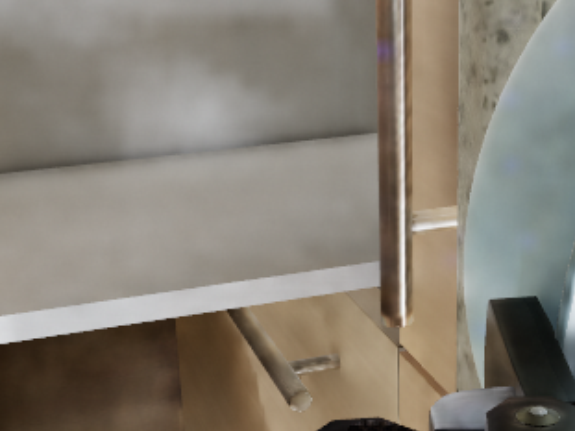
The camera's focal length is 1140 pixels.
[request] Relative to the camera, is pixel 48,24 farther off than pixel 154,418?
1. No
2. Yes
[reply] 1.
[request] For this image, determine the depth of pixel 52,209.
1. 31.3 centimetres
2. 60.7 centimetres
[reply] 2.
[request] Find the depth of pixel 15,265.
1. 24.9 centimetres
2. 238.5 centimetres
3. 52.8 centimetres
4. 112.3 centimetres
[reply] 3.
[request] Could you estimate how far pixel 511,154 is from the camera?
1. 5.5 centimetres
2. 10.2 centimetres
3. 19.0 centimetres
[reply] 3.
